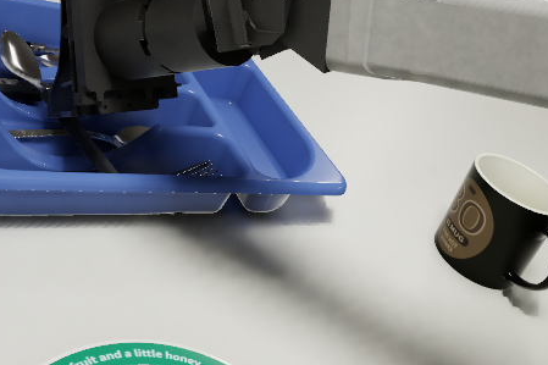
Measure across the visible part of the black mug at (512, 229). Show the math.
Actual size: about 12.0 cm
Endpoints: (482, 285), (541, 176)
Apparent size = sqrt((541 - 482)^2 + (285 - 176)^2) = 124 px
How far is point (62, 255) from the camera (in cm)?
49.8
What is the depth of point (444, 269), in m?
0.676
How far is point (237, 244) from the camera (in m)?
0.585
